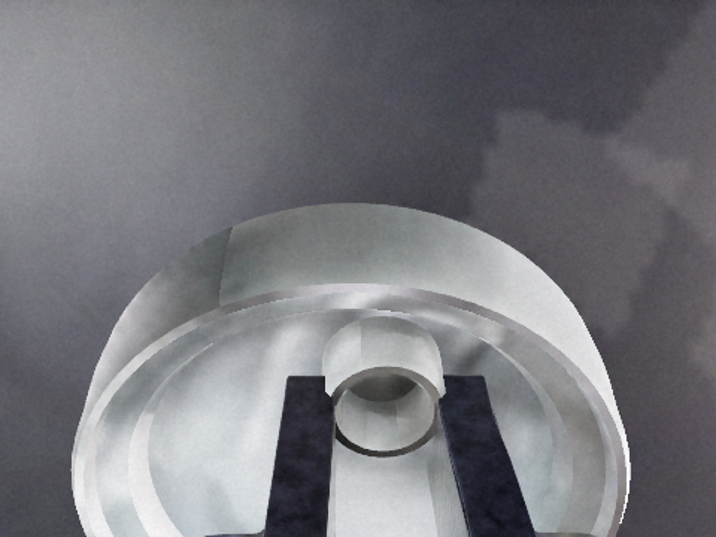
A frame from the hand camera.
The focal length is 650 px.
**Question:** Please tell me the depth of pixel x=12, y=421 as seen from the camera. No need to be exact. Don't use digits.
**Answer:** Seven inches

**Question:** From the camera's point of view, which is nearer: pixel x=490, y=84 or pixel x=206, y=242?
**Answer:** Pixel x=206, y=242

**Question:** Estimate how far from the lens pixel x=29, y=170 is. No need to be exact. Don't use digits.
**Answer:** Six inches

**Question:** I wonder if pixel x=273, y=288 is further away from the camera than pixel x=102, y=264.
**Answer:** No

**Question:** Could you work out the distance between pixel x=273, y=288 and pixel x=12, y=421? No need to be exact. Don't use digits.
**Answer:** Six inches

